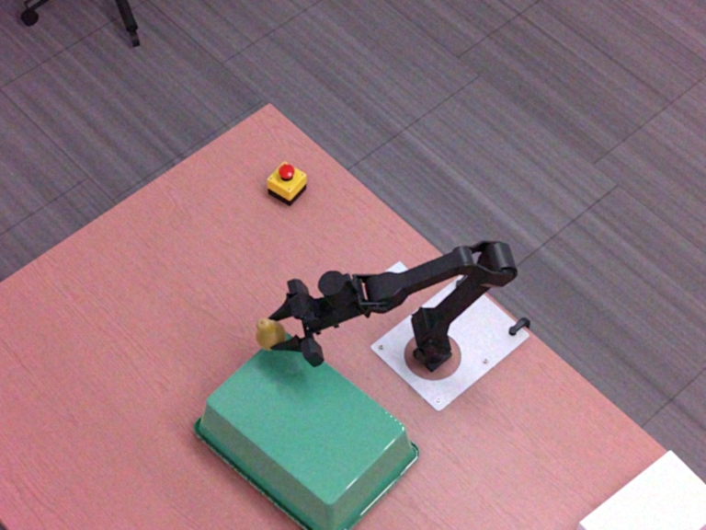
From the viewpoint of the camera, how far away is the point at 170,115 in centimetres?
442.2

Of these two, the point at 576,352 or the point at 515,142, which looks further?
the point at 515,142

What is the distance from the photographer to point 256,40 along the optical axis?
4.609m

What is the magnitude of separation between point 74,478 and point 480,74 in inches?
86.35

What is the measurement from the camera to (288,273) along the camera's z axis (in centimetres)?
320.0

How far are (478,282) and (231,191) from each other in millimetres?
768

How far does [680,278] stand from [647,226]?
0.201m

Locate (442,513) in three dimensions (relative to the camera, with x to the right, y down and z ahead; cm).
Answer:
(18.5, 51.4, 287.1)

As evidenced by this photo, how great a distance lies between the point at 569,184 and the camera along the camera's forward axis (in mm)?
4293

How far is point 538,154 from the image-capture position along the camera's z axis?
435.9 cm

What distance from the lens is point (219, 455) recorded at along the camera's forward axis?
2.923m

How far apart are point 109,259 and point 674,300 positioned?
1727 millimetres

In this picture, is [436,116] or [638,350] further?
[436,116]

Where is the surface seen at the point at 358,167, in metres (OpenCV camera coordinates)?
(0.019, -0.301, 4.316)

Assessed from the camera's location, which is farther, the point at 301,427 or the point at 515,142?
the point at 515,142

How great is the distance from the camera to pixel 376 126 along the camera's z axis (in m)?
4.411

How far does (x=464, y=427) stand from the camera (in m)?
2.984
